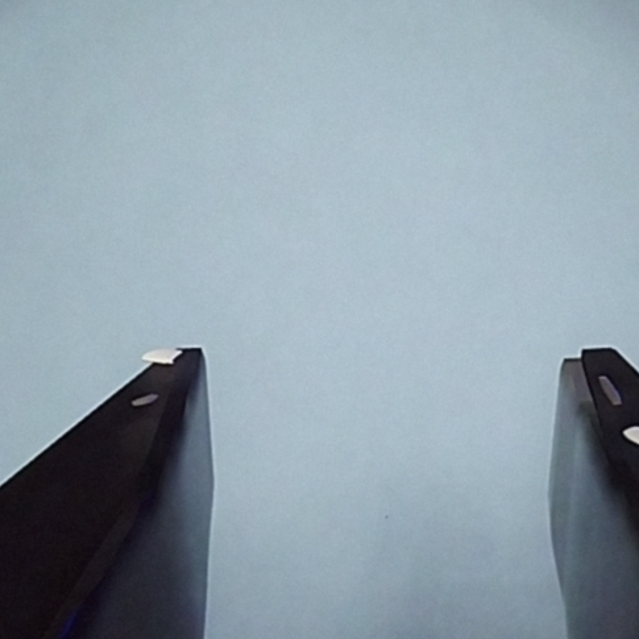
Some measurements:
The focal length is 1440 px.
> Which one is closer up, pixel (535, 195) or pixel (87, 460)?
The closer one is pixel (87, 460).
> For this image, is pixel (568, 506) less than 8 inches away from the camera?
Yes
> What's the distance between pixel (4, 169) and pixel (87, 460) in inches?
Just about 6.0 inches.
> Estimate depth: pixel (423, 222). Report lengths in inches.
Close to 6.9 inches.
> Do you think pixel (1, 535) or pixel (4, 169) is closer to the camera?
I'd say pixel (1, 535).
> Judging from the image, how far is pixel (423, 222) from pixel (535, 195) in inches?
0.6 inches
